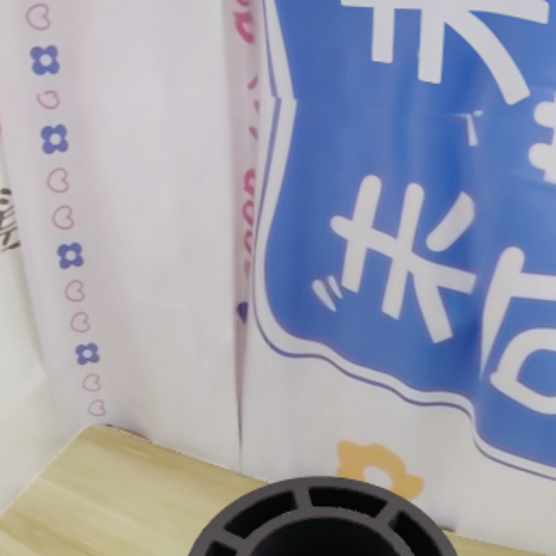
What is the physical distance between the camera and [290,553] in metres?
0.10

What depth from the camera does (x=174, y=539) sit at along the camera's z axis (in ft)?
1.68

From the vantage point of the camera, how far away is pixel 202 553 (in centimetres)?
9.3

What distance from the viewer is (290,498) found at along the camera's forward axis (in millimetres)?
109

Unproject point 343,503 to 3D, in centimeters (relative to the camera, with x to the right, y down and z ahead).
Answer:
(1.5, 5.1, 11.1)

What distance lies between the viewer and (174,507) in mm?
554

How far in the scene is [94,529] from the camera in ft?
1.70

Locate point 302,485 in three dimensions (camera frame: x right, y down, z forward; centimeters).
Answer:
(0.6, 4.6, 10.9)

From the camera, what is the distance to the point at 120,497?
1.849ft

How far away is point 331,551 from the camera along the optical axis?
10.7 cm

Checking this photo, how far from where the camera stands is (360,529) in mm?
100
